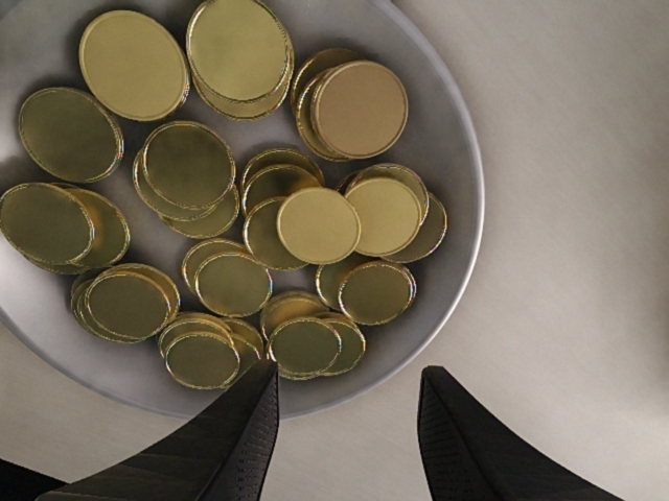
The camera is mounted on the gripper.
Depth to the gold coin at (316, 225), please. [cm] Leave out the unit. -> 16.6
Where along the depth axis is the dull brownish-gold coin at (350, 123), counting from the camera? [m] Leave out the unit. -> 0.152
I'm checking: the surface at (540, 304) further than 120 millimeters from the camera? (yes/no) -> yes
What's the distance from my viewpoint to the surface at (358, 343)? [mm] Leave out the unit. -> 198
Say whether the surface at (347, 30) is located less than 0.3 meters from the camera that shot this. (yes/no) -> yes
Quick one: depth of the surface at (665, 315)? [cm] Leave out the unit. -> 22.2
